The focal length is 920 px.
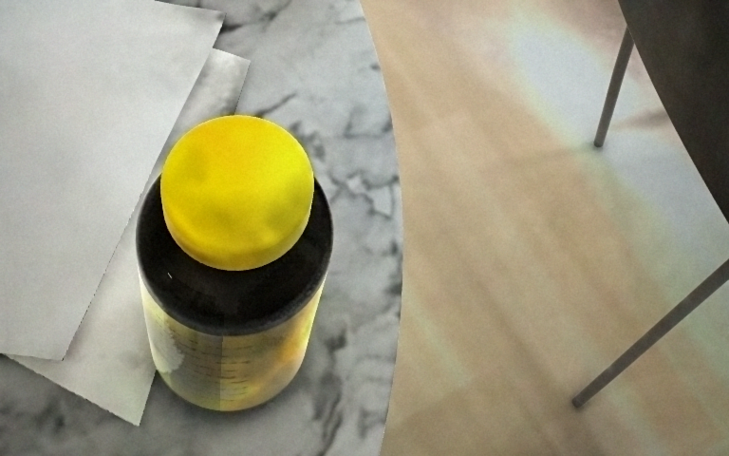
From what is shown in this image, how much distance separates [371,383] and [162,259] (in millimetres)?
164

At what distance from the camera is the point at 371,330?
0.48 metres

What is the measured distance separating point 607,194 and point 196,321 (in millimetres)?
1164

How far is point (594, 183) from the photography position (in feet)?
4.67

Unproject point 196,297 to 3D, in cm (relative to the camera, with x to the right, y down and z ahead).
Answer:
(-6.2, 2.6, 33.6)

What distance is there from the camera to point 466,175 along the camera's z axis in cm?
140.2

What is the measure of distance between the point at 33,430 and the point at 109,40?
227mm

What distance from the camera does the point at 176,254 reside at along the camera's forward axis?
33.7 centimetres

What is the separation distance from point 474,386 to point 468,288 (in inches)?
5.68

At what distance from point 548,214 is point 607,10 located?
16.76 inches

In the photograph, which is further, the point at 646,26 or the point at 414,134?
the point at 414,134

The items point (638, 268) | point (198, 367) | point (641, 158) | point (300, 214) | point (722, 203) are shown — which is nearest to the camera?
point (300, 214)

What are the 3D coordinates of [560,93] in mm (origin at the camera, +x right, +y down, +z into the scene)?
(319, -218, 1491)

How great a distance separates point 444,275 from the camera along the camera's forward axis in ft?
4.34

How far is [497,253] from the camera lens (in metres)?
1.35

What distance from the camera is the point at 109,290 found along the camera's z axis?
0.47 m

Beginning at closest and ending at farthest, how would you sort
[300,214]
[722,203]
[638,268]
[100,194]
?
[300,214], [100,194], [722,203], [638,268]

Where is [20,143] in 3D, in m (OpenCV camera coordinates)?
(-0.187, -0.046, 0.498)

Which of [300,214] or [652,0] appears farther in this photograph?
[652,0]

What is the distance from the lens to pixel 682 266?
1.38m

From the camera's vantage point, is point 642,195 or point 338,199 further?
point 642,195

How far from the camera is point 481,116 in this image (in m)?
1.45

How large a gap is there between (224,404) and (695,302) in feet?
2.40
